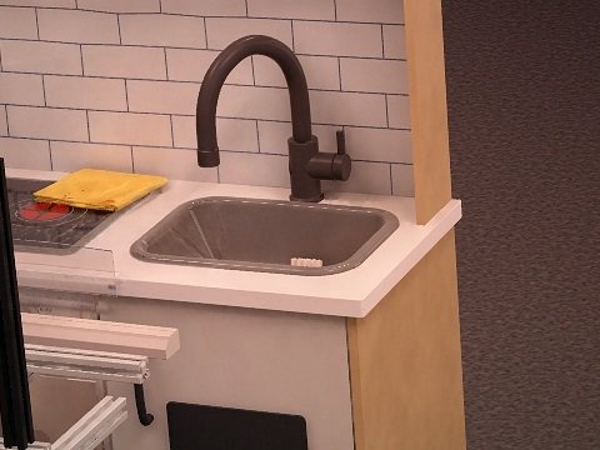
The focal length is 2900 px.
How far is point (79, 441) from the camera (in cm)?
252.6
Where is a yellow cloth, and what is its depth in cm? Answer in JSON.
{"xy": [89, 189], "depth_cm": 306.0}
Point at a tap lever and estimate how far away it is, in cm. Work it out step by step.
Position in the image: (339, 168)
Opposite edges: (341, 130), (341, 181)
Span in pixels = 181 − 130 = 51 px
True span ≈ 5.3 cm
Distance = focal length × true span ÷ span in pixels = 2900 × 5.3 ÷ 51 = 301.4 cm
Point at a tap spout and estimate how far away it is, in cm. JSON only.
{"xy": [209, 95], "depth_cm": 288.6}
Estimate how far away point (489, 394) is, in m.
4.08
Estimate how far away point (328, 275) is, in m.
2.80
